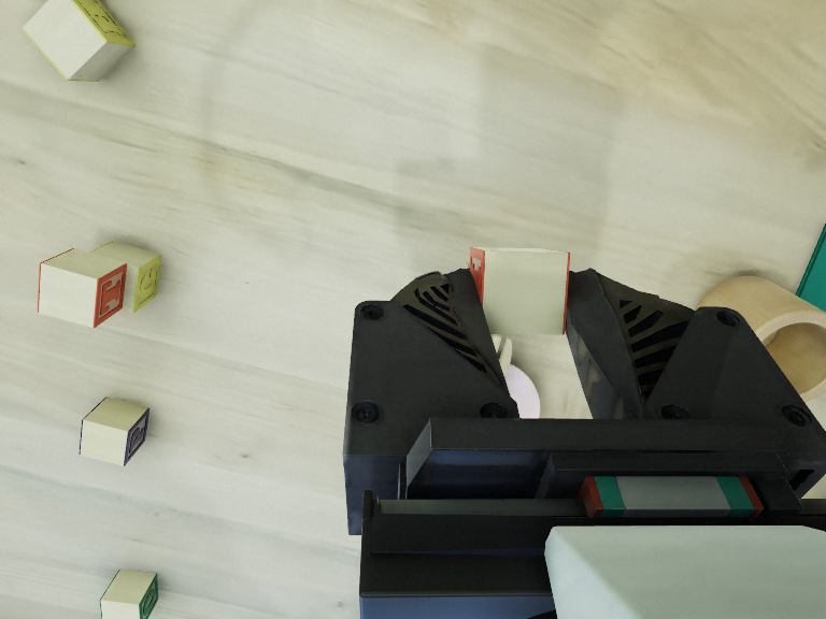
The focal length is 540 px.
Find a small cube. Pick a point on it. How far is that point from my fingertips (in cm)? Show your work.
Where the fingertips would meet: at (514, 266), depth ~ 20.2 cm
Small cube: at (124, 434), depth ~ 34.9 cm
Forward = object depth - fingertip depth = 34.9 - 20.2 = 14.7 cm
Right of the fingertips ~ -22.5 cm
Down from the fingertips ~ 9.7 cm
Distance = sqrt(forward**2 + right**2 + down**2) = sqrt(14.7**2 + (-22.5)**2 + 9.7**2) = 28.6 cm
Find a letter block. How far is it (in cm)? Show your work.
Position in the image: (533, 281)
Edges: (477, 290), (567, 292)
Span in the image = sqrt((567 - 477)**2 + (292 - 290)**2) = 90 px
True span ~ 3.1 cm
Depth = focal length * true span / span in the image = 540 * 3.1 / 90 = 18.6 cm
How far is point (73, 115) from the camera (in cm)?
30.4
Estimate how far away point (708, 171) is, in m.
0.308
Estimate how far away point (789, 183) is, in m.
0.309
